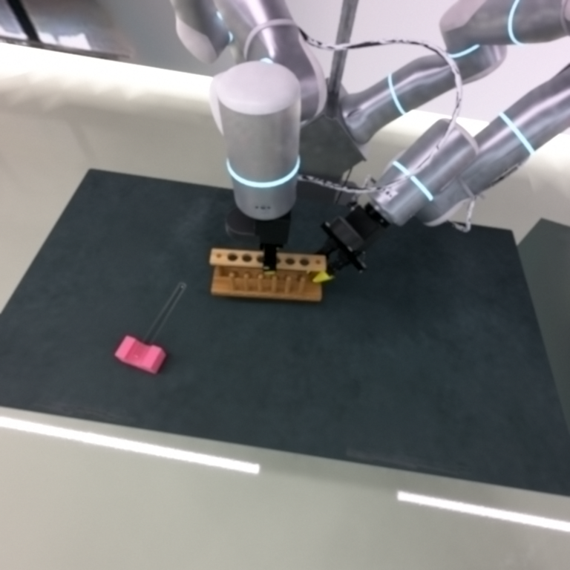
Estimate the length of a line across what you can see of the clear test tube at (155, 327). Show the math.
Real size ≈ 19.7 cm
Edges: (136, 359), (184, 283)
Apparent size = √((184 − 136)² + (359 − 283)²) = 90 px
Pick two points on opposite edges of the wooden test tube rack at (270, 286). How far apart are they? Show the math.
Real size ≈ 22.6 cm
Edges: (214, 271), (314, 278)
Apparent size = √((314 − 214)² + (278 − 271)²) = 100 px
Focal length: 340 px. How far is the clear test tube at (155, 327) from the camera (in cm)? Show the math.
Distance from the camera = focal length × real size ÷ apparent size = 340 × 19.7 ÷ 90 = 74.4 cm
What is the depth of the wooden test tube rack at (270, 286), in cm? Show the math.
Distance from the camera = focal length × real size ÷ apparent size = 340 × 22.6 ÷ 100 = 76.8 cm
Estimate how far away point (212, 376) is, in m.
0.696
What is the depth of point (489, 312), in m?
0.816
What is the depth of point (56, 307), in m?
0.747
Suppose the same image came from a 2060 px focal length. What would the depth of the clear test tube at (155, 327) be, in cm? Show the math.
Distance from the camera = focal length × real size ÷ apparent size = 2060 × 19.7 ÷ 90 = 450.9 cm
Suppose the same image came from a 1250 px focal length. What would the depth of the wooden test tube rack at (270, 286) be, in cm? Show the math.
Distance from the camera = focal length × real size ÷ apparent size = 1250 × 22.6 ÷ 100 = 282.5 cm
